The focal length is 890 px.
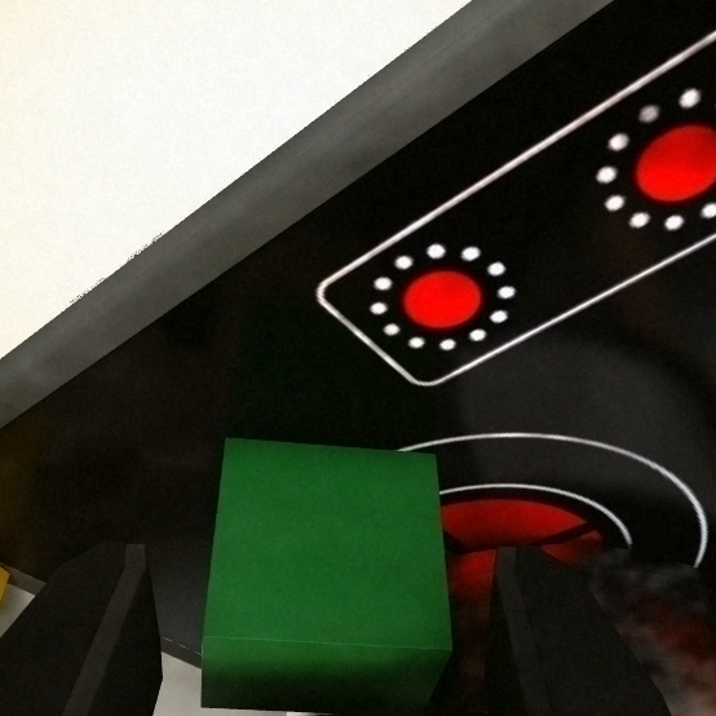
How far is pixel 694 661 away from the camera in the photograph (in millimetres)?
155

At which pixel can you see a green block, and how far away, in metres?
[303, 553], 0.139 metres

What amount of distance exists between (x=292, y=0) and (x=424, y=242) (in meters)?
0.036

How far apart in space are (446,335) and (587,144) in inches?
1.45

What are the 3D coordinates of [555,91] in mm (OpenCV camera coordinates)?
(24, -32, 107)

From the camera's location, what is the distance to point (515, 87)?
10.6 centimetres

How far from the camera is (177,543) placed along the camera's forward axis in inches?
7.01

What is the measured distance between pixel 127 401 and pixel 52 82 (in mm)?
56

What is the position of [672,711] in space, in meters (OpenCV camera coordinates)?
(0.052, 0.059, 0.146)

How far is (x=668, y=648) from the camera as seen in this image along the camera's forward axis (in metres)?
0.155

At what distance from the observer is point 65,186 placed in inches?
4.71

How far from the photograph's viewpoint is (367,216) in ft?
0.392

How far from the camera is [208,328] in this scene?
0.134m

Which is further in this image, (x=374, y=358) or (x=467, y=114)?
(x=374, y=358)

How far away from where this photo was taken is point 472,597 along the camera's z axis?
0.164 metres

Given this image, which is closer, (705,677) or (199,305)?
(199,305)

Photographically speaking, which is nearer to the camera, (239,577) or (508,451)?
(239,577)

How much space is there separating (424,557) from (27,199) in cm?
8.0
